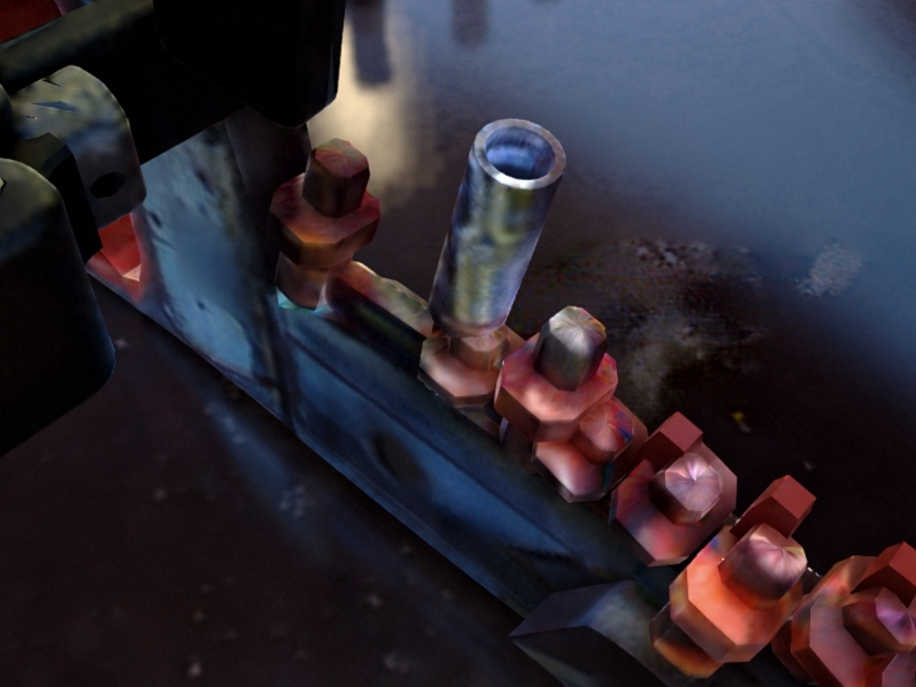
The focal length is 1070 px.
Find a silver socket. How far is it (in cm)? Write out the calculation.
Location: (476, 289)
Edges: (451, 216), (536, 245)
Size in pixels = √((536 − 451)² + (245 − 216)²) = 90 px
Physical size ≈ 1.2 cm
Distance from the camera = focal length × physical size ÷ size in pixels = 1070 × 1.2 ÷ 90 = 14.3 cm
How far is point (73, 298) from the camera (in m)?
0.114
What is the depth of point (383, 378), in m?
0.177
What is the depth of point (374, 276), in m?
0.176
